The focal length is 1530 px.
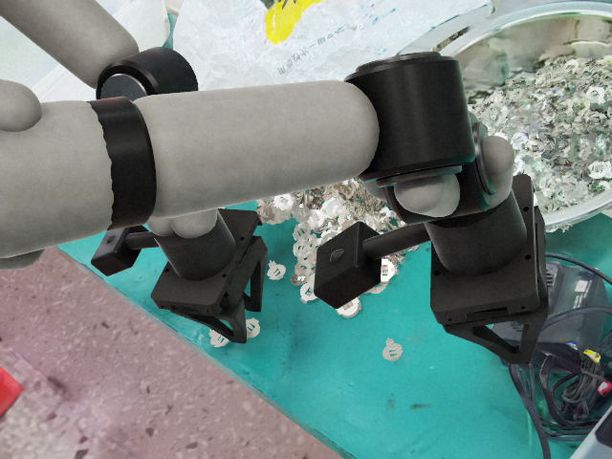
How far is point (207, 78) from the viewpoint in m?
1.503

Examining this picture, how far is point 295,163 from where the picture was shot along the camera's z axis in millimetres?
758

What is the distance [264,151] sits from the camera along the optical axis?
2.458 ft

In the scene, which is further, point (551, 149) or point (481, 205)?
point (551, 149)

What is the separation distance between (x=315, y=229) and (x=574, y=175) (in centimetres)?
24.6

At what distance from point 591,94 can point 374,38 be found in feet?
0.665

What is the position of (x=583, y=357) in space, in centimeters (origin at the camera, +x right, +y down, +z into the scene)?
(21.7, 10.0, 119.6)

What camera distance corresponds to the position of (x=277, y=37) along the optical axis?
146.1 cm

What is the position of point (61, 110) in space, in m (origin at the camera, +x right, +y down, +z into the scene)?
(-0.115, -0.056, 0.722)

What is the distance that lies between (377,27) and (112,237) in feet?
1.022

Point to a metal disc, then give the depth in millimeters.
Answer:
(385,352), 1299 millimeters

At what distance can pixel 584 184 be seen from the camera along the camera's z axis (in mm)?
1310

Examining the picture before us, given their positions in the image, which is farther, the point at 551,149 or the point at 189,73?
the point at 551,149

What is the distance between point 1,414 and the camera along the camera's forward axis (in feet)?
8.053

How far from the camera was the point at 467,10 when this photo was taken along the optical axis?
139.7cm

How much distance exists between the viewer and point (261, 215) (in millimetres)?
1420

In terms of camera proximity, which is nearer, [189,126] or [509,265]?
[189,126]

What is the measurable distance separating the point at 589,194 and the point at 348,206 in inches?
8.95
